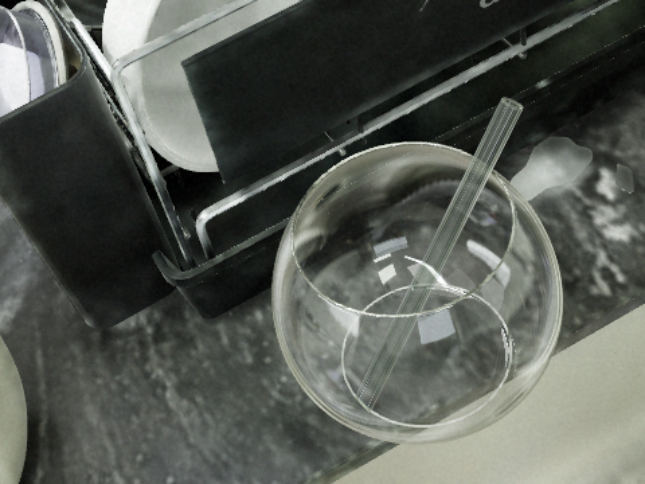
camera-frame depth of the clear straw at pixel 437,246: 47.5 centimeters.
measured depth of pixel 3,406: 49.0 centimeters.
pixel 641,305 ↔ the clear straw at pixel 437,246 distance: 13.0 centimeters.
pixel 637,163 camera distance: 58.4 centimeters.
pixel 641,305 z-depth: 55.0 centimeters.
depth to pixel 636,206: 56.8 centimeters.
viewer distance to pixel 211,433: 52.8 centimeters.
